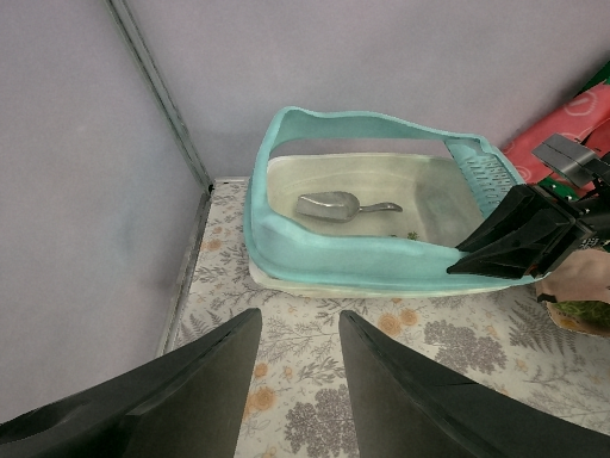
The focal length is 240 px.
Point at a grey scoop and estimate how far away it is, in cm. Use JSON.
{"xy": [323, 209], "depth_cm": 56.7}
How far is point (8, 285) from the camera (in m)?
0.228
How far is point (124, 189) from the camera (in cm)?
38.0
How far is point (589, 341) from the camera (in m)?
0.410
